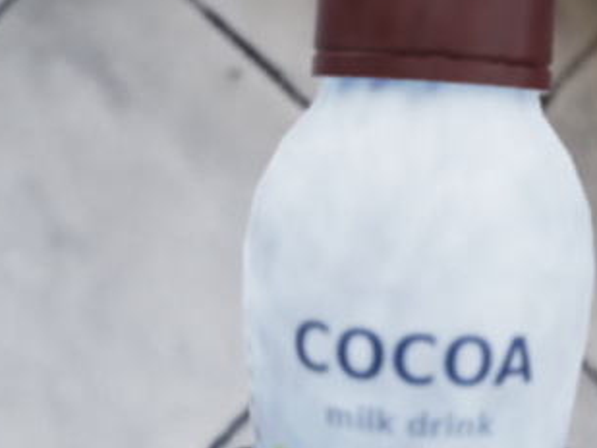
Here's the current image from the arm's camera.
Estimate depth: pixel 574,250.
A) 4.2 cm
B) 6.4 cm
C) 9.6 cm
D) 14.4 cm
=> D)
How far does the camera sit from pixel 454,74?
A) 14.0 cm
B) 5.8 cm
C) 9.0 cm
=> A)
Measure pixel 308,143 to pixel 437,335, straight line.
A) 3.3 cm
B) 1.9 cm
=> A)
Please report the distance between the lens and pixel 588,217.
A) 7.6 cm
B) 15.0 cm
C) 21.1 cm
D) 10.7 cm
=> B)
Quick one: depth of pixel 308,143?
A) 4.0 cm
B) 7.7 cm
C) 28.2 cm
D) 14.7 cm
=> D)
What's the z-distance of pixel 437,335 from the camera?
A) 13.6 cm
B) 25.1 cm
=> A)
